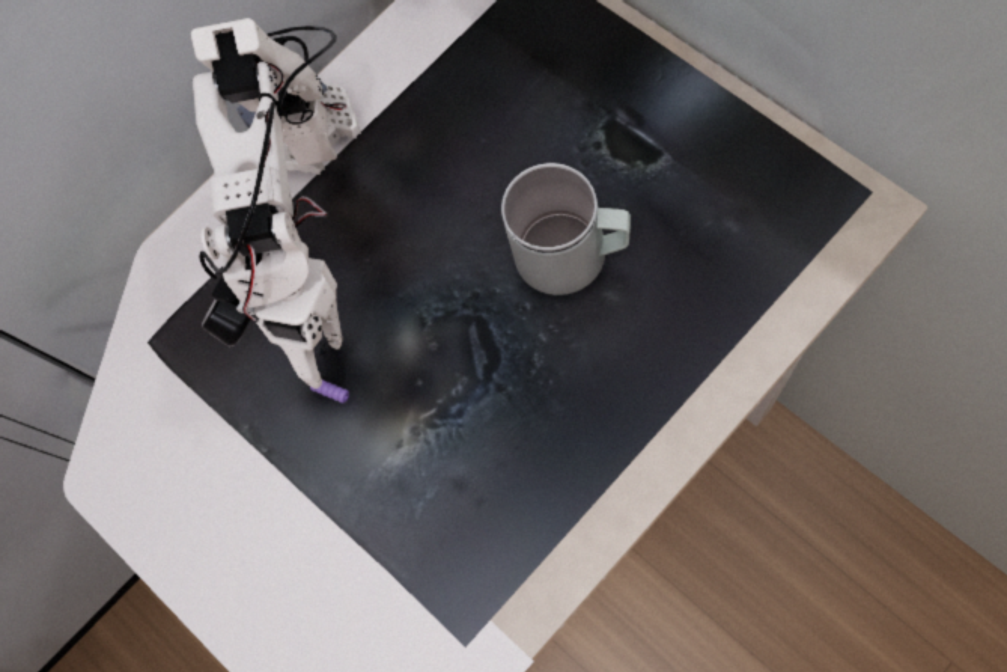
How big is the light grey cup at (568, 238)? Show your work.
Real size ~ 12.3 cm
Endpoints: (511, 181), (600, 270)
Size in pixels = sqrt((600 - 511)**2 + (270 - 181)**2) = 126 px
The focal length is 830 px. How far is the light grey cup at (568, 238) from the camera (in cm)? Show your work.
Depth = focal length * real size / size in pixels = 830 * 12.3 / 126 = 81.0 cm
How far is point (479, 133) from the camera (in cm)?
88.5
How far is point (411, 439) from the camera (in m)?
0.803
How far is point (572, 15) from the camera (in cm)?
91.6
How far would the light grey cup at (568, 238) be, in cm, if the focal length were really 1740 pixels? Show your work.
Depth = focal length * real size / size in pixels = 1740 * 12.3 / 126 = 169.9 cm
